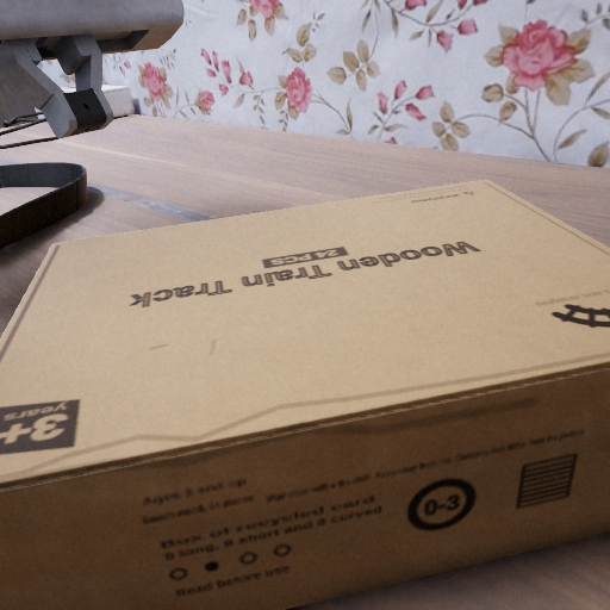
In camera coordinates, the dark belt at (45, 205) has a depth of eighteen inches.
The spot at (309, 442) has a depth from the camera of five inches.
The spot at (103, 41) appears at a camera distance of thirteen inches.
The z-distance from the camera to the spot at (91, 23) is twelve inches.
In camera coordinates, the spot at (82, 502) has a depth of five inches.
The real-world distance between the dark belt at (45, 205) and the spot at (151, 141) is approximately thirteen inches.
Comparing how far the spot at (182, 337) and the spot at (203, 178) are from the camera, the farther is the spot at (203, 178).
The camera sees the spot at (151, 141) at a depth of twenty-nine inches.
